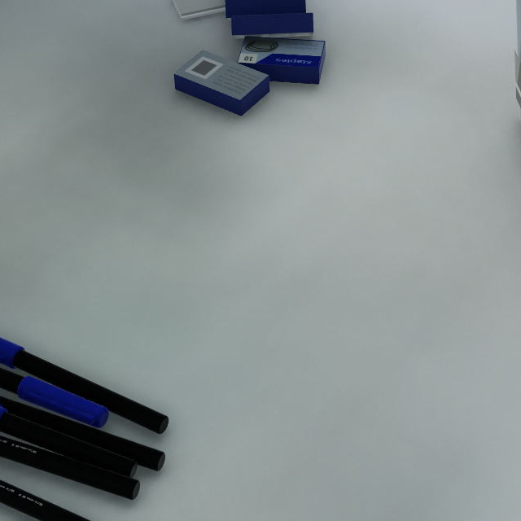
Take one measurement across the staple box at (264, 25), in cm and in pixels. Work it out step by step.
True span ≈ 5.1 cm
Opposite edges: (231, 27), (313, 24)
Span in pixels = √((313 - 231)² + (27 - 24)²) = 82 px
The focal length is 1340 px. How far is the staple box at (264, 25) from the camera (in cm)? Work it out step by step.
Distance = focal length × true span / span in pixels = 1340 × 5.1 / 82 = 83.3 cm
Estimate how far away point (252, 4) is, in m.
0.85
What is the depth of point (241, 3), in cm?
84.6
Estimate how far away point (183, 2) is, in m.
0.89
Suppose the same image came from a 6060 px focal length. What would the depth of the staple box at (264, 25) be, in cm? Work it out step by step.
Distance = focal length × true span / span in pixels = 6060 × 5.1 / 82 = 376.9 cm
